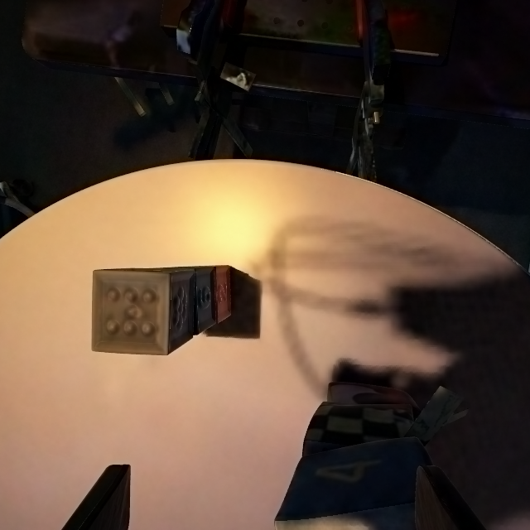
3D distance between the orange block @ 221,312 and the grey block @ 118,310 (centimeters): 13.5
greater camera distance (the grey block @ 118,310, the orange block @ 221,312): orange block
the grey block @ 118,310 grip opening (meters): 0.074
